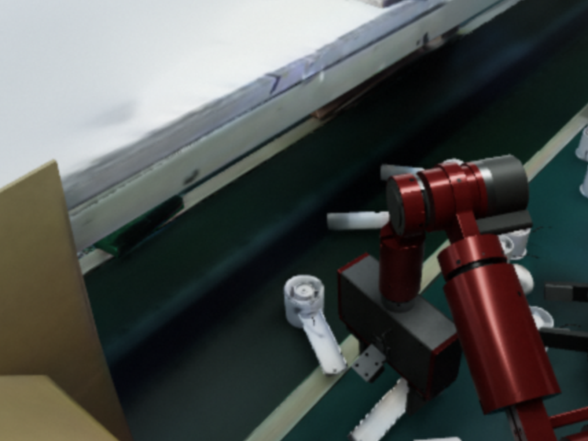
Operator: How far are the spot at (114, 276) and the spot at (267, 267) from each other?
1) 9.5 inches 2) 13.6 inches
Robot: 1)
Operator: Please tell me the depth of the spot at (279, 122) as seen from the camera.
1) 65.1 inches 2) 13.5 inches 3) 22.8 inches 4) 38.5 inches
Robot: 3)
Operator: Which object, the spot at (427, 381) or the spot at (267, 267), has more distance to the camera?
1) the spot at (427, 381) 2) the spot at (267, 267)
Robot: 2)
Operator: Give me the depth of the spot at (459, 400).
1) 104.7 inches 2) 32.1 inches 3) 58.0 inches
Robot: 2)
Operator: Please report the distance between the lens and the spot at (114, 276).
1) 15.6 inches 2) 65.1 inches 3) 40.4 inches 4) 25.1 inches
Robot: 3)
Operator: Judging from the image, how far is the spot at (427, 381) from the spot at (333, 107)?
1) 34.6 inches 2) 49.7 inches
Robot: 1)
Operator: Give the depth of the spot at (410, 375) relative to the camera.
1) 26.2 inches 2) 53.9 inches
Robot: 1)
